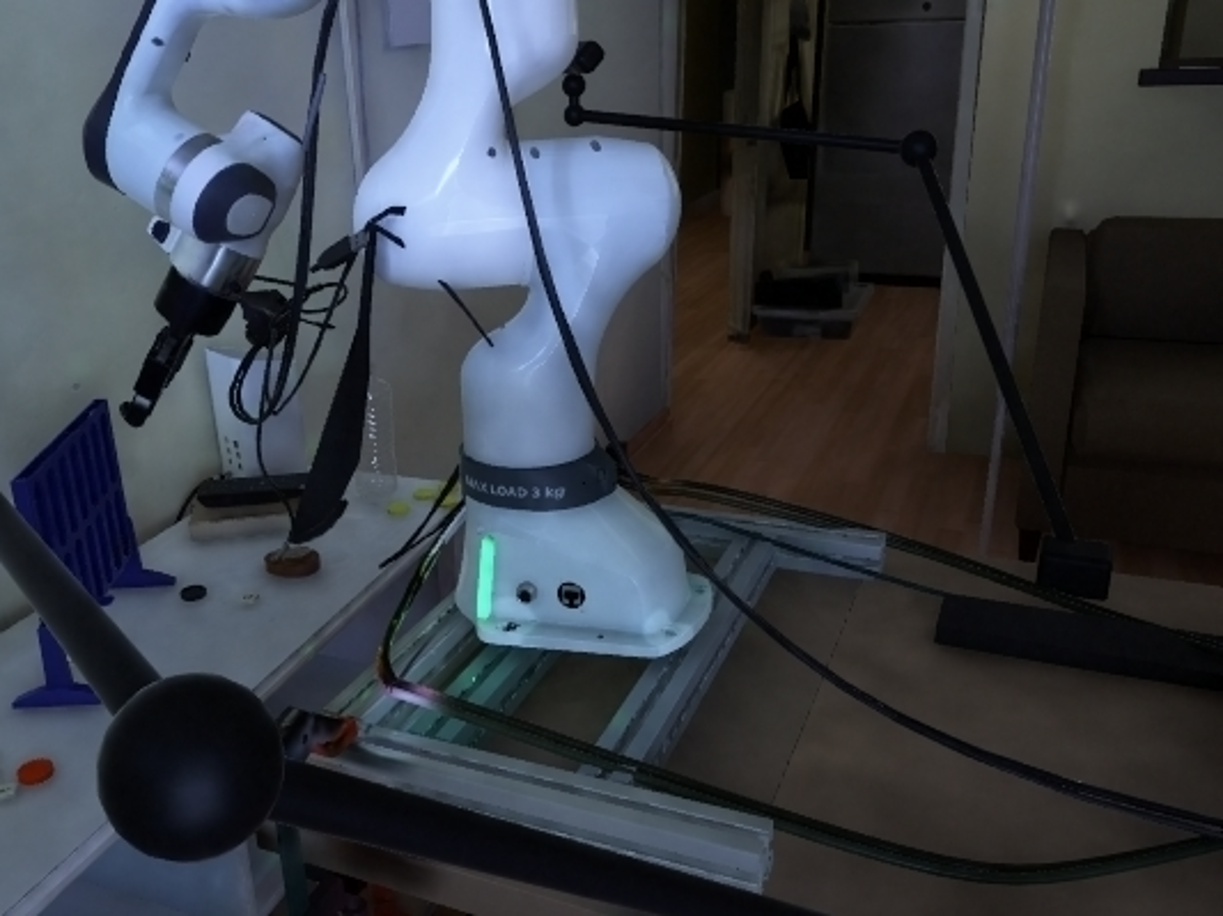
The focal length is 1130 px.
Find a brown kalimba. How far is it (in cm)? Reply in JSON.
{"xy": [297, 556], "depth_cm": 142.9}
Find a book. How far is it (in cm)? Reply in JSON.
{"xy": [214, 526], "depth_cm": 152.7}
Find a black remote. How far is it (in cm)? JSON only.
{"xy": [230, 490], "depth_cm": 155.7}
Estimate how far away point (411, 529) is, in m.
1.534
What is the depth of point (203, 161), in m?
1.056
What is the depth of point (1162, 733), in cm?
83.9
